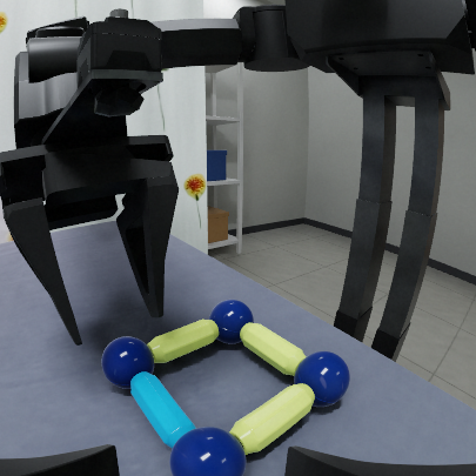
> fingertips—the yellow stick at (x=195, y=337) distance (millimetres)? Leave out the unit.
119
> Tell me the gap between the fingertips and the light blue stick at (x=148, y=397). [millimetres] Leave out the unit.
76
> Is the gripper going to be short of the spot at pixel (x=55, y=362) even after moving 60 millimetres in the direction it points? True or false?
True
> How far to the side of the end effector does the spot at pixel (x=125, y=454) lie (millimetres)? Leave out the unit. Count right as positive.
-42
